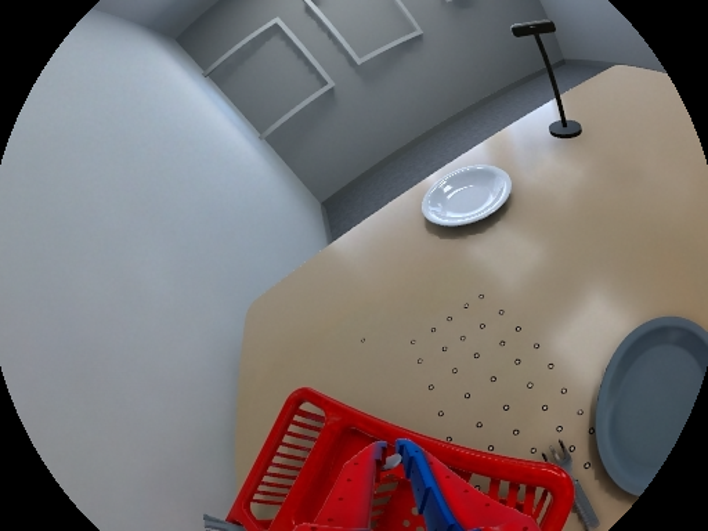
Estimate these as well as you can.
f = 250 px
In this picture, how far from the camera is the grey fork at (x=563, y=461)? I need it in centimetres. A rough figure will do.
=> Approximately 11 cm.
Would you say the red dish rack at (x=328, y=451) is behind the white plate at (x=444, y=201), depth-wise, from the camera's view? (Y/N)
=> N
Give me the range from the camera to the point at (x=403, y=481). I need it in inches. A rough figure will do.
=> Roughly 7 in.
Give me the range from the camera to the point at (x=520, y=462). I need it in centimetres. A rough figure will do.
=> Its depth is about 11 cm.
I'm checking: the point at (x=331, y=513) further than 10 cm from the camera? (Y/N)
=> N
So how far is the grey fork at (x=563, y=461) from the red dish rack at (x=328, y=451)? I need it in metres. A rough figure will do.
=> Somewhere around 0.22 m.
